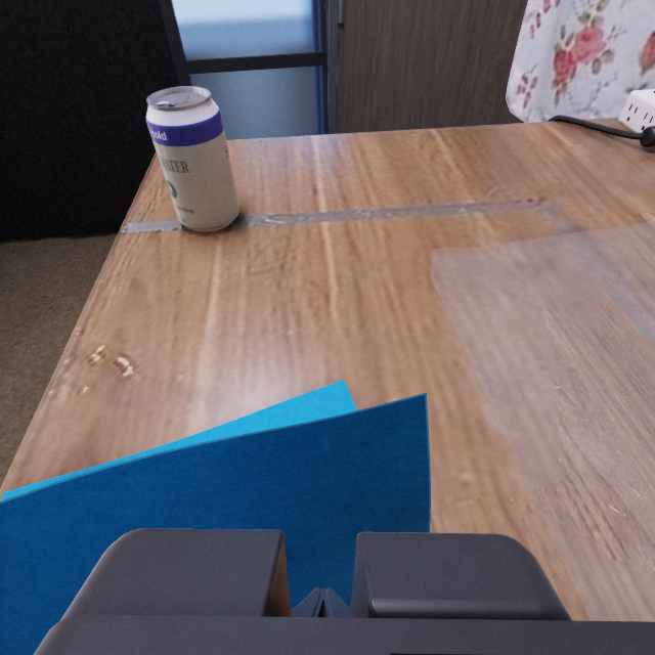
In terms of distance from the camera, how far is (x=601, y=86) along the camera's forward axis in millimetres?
660

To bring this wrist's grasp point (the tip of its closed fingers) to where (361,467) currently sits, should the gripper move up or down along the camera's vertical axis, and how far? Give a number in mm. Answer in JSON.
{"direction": "up", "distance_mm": 47}

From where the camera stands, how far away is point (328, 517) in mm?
147

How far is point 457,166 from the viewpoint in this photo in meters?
0.52

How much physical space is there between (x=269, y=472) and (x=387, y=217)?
0.36m

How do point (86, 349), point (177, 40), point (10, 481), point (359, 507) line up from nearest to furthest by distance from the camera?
point (359, 507) < point (10, 481) < point (86, 349) < point (177, 40)

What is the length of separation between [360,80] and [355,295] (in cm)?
154.5

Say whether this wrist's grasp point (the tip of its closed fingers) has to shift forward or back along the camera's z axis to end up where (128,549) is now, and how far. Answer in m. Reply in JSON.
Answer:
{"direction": "back", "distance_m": 0.096}

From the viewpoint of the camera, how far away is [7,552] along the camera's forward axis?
4.76 inches

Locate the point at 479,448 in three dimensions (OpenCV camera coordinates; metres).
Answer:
(0.096, 0.077, 0.260)

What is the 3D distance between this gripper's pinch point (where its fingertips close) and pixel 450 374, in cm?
19.3

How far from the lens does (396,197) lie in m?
0.47

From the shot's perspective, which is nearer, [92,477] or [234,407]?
[92,477]

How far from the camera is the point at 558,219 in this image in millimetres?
434

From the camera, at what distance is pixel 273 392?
29.3cm

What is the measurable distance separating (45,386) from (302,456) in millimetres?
1541

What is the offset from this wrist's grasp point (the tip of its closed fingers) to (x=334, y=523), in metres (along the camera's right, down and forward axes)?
(0.004, -0.022, 0.008)

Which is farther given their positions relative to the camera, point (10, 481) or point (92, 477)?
point (10, 481)

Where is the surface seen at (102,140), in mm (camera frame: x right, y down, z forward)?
(-879, -731, 1608)

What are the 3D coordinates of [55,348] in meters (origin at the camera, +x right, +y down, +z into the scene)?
(-0.971, 0.075, 1.468)

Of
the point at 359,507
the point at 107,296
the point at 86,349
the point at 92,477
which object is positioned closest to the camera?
the point at 92,477

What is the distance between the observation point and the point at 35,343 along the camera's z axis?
1.49 metres

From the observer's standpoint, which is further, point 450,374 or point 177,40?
point 177,40

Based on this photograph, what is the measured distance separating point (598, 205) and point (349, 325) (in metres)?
0.33

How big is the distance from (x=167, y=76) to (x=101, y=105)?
0.901 ft

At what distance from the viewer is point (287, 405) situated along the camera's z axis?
10.86 inches

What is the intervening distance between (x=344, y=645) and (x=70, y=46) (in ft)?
6.14
